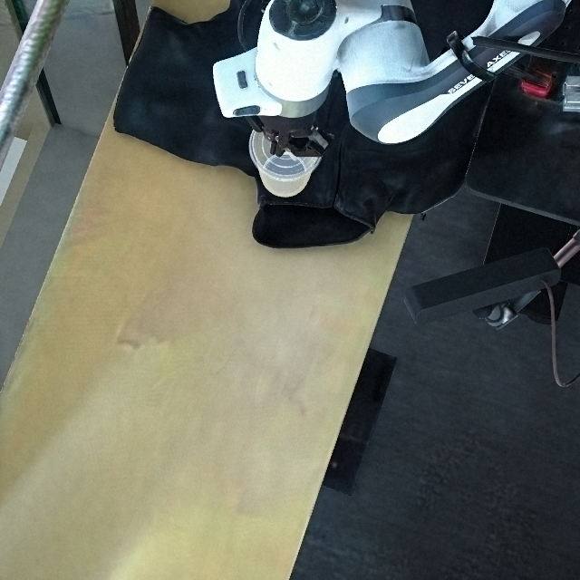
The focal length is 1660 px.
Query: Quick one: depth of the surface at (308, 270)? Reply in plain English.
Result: The image puts the surface at (308, 270) at a depth of 8 ft.
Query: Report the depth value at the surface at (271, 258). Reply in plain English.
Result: The image puts the surface at (271, 258) at a depth of 8 ft.
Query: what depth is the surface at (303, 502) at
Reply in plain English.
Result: The camera is separated from the surface at (303, 502) by 7 ft.
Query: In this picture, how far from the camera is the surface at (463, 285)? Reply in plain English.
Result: In camera coordinates, the surface at (463, 285) has a depth of 6 ft.
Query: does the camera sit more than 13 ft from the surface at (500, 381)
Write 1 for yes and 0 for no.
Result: 0
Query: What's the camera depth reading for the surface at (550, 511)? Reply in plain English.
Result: The image puts the surface at (550, 511) at a depth of 10 ft.
